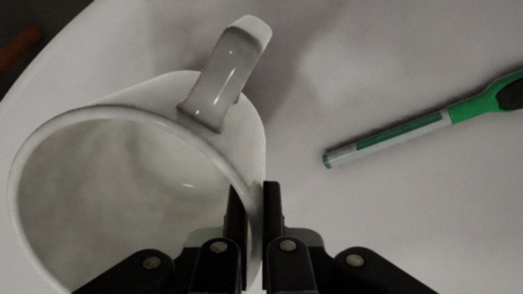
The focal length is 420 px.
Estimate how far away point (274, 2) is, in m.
0.228
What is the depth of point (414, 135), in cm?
24.0
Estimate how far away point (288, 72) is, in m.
0.243
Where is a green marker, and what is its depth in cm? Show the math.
Pixel: (429, 121)
Edges: (323, 163), (449, 116)
Apparent span = √((449 - 323)² + (163 - 116)²) = 134 px
Actual span ≈ 7.4 cm
Distance = focal length × actual span / apparent span = 420 × 7.4 / 134 = 23.2 cm
